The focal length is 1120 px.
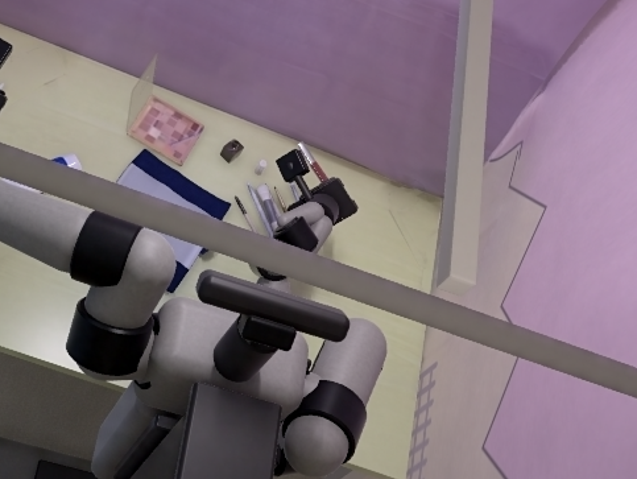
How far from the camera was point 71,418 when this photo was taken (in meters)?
2.47

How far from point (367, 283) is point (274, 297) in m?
0.60

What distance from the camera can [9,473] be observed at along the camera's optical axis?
85.13 inches

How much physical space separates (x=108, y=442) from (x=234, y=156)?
66.8 centimetres

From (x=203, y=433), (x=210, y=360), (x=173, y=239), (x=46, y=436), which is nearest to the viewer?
(x=203, y=433)

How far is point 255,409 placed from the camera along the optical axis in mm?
1281

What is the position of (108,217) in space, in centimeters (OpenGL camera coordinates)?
(-24.5, 2.6, -129.1)

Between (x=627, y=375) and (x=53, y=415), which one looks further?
(x=53, y=415)

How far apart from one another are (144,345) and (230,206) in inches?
26.94

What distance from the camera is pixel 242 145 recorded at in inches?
80.08

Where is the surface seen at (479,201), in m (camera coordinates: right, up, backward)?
(0.095, 0.023, -0.665)

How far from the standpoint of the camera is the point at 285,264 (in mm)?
631

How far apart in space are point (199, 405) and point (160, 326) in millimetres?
137

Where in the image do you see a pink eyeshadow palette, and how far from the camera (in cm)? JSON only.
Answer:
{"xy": [173, 136], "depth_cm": 201.3}

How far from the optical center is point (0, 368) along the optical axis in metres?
2.46

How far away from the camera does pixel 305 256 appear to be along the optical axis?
635 millimetres

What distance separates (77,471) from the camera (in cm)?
221.1

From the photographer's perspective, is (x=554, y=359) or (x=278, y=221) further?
(x=278, y=221)
